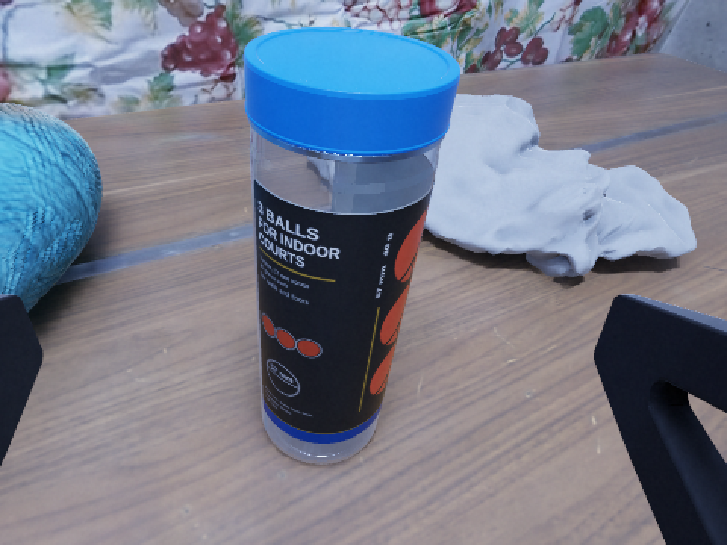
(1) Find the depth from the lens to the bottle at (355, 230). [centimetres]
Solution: Roughly 14.2 cm
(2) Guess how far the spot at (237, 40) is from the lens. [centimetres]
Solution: Roughly 54.6 cm
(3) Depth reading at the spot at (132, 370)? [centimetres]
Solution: Roughly 26.2 cm
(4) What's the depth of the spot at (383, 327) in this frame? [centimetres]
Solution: Roughly 18.0 cm
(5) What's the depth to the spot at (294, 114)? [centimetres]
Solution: Roughly 12.2 cm
